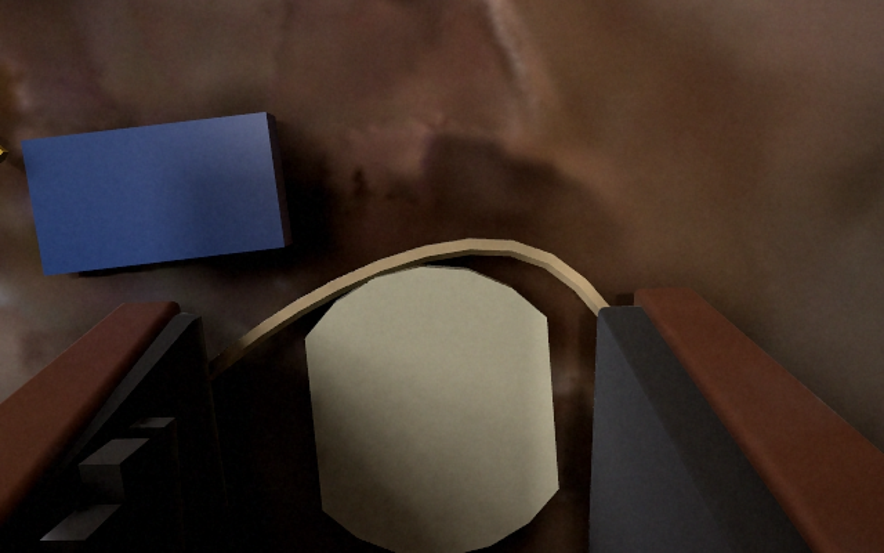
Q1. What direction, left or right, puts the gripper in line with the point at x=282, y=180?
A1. Confirmed: left.

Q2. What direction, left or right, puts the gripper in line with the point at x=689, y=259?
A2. Confirmed: right.

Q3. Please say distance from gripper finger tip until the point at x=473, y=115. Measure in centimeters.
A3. That's about 2.7 centimeters.

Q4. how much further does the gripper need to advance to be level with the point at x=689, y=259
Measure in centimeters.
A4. I'd say 0.7 centimeters.

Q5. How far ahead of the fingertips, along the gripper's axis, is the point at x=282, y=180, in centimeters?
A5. Around 0.7 centimeters to go.

